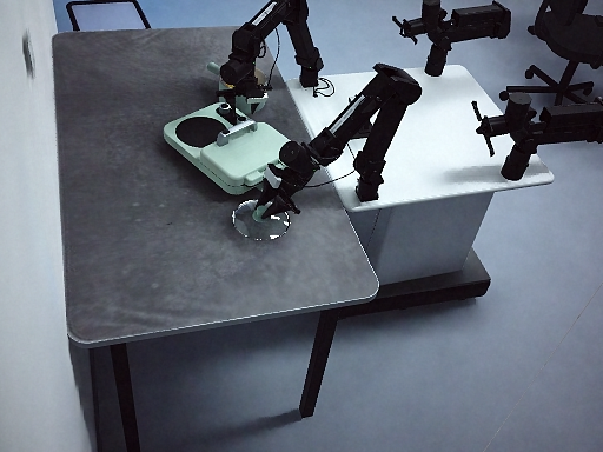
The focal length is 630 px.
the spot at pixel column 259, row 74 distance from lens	2.15 metres
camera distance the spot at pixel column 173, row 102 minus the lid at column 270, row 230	0.41 metres
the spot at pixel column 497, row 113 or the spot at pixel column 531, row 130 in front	the spot at pixel column 531, row 130
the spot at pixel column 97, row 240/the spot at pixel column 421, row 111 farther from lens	the spot at pixel column 421, row 111
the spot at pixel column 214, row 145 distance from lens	1.83 metres
